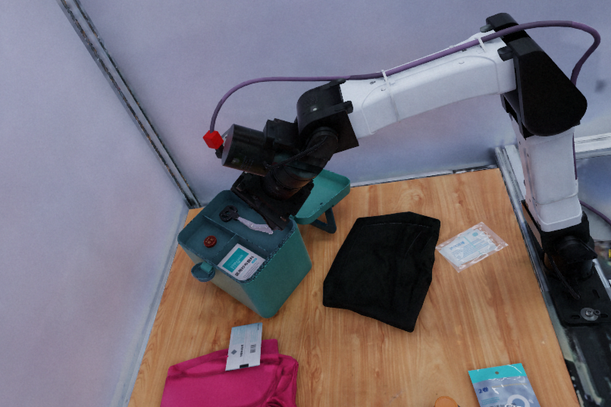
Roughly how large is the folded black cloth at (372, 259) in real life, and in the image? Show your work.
True span ≈ 17.6 cm
Opposite edges: (339, 249), (431, 278)
Span in pixels = √((431 − 339)² + (278 − 249)²) = 96 px
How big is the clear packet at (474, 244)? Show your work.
True span ≈ 10.1 cm
Opposite edges: (446, 259), (495, 233)
Span in pixels = √((495 − 446)² + (259 − 233)²) = 55 px
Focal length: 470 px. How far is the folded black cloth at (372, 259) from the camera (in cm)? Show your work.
Depth = focal length × true span ÷ span in pixels = 470 × 17.6 ÷ 96 = 86.2 cm
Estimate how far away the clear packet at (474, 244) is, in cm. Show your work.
Depth = focal length × true span ÷ span in pixels = 470 × 10.1 ÷ 55 = 86.3 cm
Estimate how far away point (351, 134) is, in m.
0.555
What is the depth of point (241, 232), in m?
0.934
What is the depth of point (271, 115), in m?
1.038
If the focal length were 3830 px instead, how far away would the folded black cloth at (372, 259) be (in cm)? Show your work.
Depth = focal length × true span ÷ span in pixels = 3830 × 17.6 ÷ 96 = 702.2 cm
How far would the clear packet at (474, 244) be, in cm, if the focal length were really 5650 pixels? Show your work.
Depth = focal length × true span ÷ span in pixels = 5650 × 10.1 ÷ 55 = 1037.5 cm
